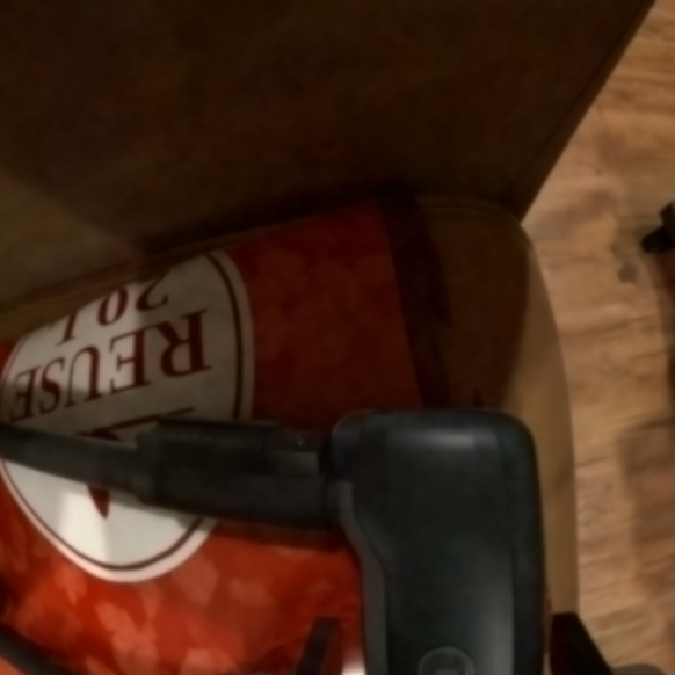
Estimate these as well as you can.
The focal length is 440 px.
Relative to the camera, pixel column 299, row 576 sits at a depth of 5 in.
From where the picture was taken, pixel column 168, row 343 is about 6 in away.
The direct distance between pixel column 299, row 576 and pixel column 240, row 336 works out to 3 in.
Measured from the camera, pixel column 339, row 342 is 6 in away.
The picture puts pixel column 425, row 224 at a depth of 7 in.
